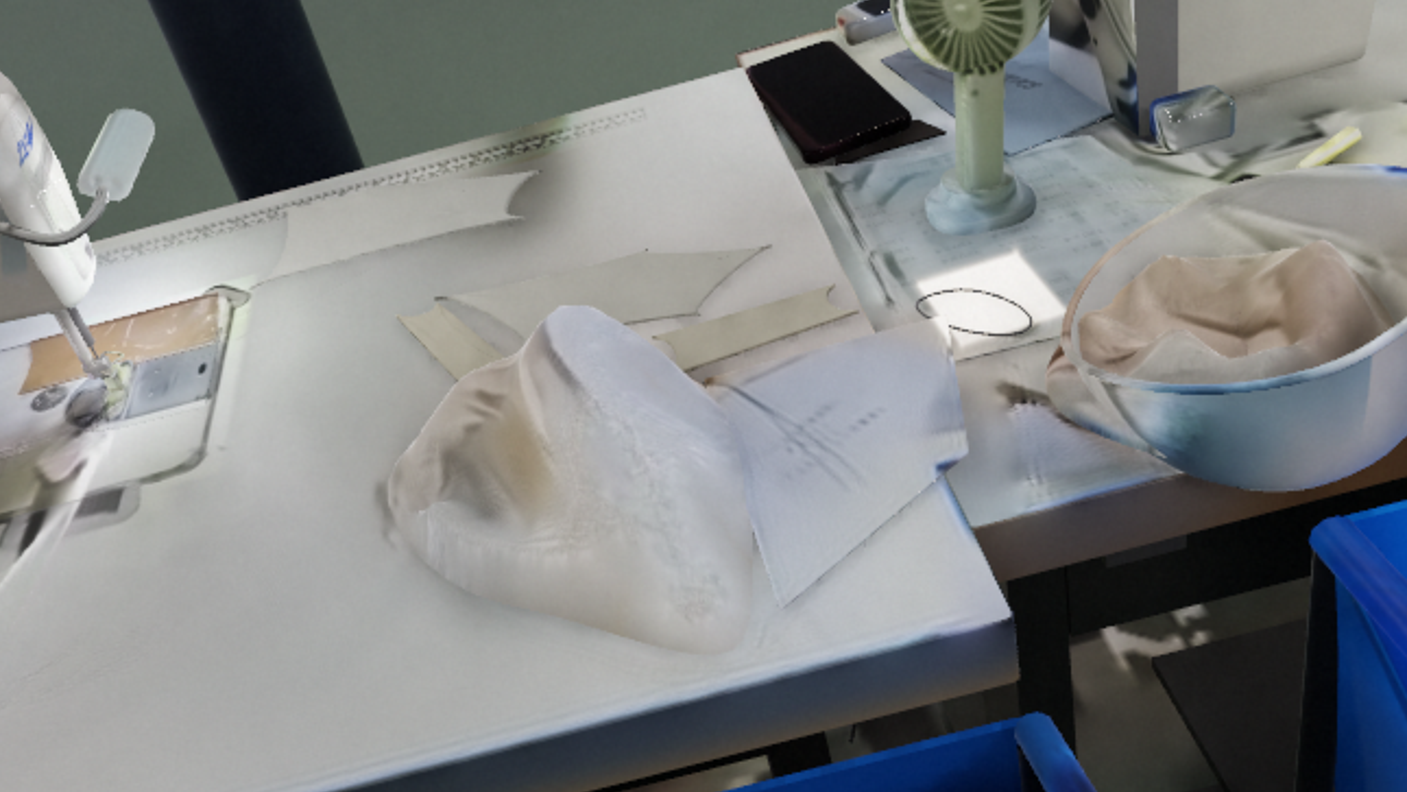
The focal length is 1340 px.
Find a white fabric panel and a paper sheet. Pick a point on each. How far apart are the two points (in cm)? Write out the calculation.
White fabric panel: at (347, 217), depth ≈ 94.5 cm
Paper sheet: at (814, 413), depth ≈ 66.6 cm
Offset across the image ≈ 30.3 cm
Depth offset = 94.5 - 66.6 = 27.9 cm
Distance = √(offset across the image² + depth offset²) = √(30.3² + 27.9²) = 41.2 cm
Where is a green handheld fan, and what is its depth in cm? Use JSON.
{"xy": [947, 18], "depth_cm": 71.7}
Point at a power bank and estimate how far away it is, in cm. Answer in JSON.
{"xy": [851, 29], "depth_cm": 101.1}
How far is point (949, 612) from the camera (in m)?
0.552
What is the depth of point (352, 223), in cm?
93.5
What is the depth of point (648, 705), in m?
0.549
